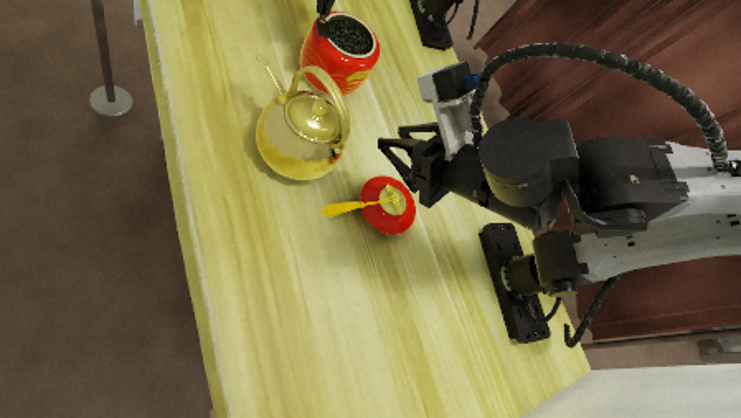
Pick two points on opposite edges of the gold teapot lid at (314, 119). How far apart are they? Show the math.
Actual span ≈ 8.0 cm
Edge pixels: (292, 97), (333, 138)
Span in pixels = √((333 − 292)² + (138 − 97)²) = 58 px
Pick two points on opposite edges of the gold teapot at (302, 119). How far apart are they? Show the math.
Actual span ≈ 15.7 cm
Edge pixels: (302, 68), (302, 180)
Span in pixels = 180 − 68 = 112 px
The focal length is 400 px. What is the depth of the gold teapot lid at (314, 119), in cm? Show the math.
Distance = focal length × actual span / span in pixels = 400 × 8.0 / 58 = 55.2 cm
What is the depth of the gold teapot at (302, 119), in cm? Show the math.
Distance = focal length × actual span / span in pixels = 400 × 15.7 / 112 = 56.1 cm
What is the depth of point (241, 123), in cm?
61.1
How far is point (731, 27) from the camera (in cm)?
129.1
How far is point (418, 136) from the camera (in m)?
0.764
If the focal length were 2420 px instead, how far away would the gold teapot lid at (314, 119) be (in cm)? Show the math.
Distance = focal length × actual span / span in pixels = 2420 × 8.0 / 58 = 333.8 cm
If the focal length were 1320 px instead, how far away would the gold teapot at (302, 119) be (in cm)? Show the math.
Distance = focal length × actual span / span in pixels = 1320 × 15.7 / 112 = 185.0 cm
